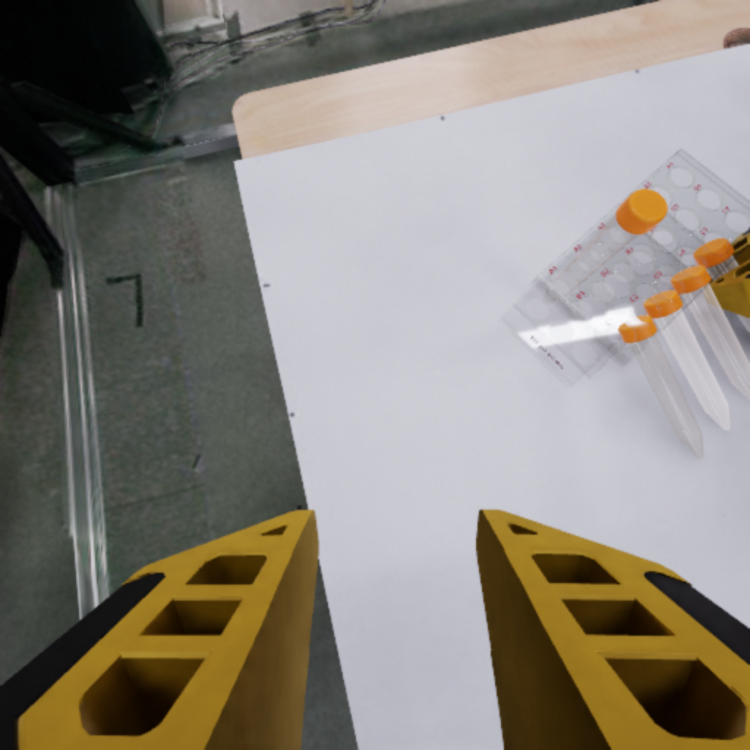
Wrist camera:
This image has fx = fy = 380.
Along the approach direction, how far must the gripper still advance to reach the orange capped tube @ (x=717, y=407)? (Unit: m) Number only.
0.183
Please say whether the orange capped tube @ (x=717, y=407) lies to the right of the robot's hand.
Yes
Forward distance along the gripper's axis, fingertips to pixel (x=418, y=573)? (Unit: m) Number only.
0.117
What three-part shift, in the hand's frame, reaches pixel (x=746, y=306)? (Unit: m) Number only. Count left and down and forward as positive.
[-0.246, -0.004, 0.197]
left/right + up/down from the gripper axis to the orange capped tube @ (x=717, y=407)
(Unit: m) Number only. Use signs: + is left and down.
[-0.243, 0.069]
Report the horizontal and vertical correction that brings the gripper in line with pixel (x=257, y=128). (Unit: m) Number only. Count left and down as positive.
[0.138, -0.138]
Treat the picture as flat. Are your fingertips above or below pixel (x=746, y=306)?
Below
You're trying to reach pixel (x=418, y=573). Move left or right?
right
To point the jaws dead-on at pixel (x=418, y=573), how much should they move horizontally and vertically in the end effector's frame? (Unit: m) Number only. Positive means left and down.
[-0.022, 0.171]
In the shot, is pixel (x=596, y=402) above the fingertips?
Yes
